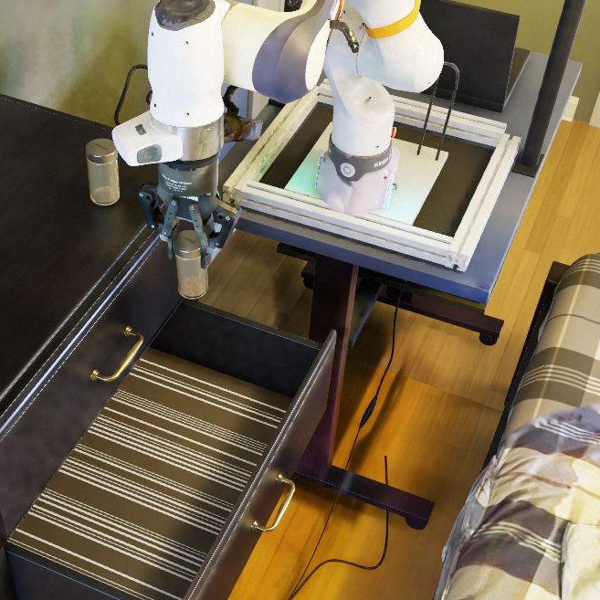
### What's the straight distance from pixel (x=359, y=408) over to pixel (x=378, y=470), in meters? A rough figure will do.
Around 0.2 metres, point to point.

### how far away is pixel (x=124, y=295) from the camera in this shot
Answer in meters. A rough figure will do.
Close to 1.4 metres.

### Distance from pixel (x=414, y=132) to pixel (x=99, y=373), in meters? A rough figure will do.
1.1 metres

